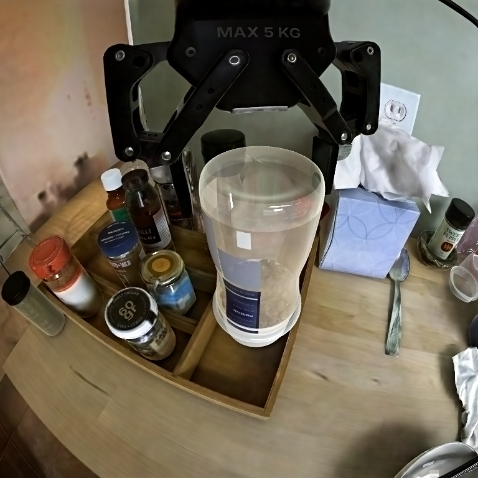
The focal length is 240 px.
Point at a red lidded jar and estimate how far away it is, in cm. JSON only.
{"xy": [80, 294], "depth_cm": 25.5}
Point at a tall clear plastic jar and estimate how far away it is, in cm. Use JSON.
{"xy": [253, 277], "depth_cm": 15.3}
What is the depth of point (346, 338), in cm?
26.5
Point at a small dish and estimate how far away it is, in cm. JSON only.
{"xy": [423, 243], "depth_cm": 33.6}
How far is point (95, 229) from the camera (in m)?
0.366
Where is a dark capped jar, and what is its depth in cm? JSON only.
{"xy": [442, 243], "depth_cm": 30.1}
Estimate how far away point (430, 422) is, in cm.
16.3
